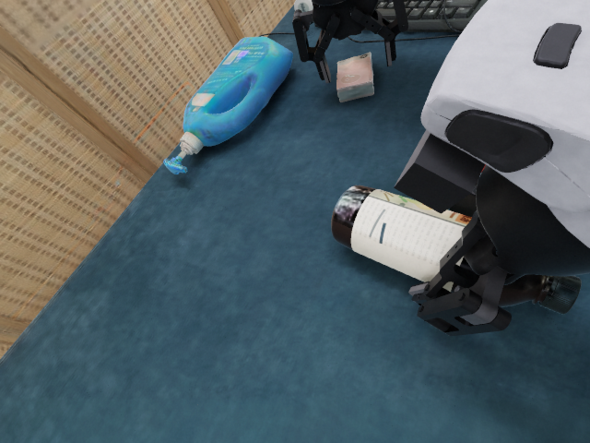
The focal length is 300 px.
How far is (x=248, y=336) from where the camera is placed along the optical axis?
0.331 m

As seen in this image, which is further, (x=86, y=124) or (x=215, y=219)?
(x=86, y=124)

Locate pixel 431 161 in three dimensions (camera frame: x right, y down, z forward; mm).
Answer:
(56, -25, 123)

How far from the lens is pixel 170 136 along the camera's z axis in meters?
0.838

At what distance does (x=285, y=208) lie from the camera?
0.404 m

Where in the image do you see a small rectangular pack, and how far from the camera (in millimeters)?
(356, 71), 458 millimeters

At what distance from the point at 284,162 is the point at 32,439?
1.527 ft

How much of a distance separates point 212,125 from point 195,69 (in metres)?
0.487

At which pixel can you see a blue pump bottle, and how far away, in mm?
(252, 66), 499 mm

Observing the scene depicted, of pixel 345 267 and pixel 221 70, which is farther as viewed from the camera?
pixel 221 70

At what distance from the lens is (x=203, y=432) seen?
29.8 cm

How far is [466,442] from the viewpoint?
22.7cm

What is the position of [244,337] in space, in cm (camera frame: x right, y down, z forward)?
(-5.5, 12.7, 33.2)

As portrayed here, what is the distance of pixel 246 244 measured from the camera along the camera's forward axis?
0.397 meters

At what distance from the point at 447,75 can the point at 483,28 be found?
2.5cm

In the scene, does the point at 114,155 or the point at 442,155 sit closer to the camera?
the point at 442,155

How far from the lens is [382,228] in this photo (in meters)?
0.270

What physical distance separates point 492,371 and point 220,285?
0.288 meters

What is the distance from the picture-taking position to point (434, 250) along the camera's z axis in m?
0.245
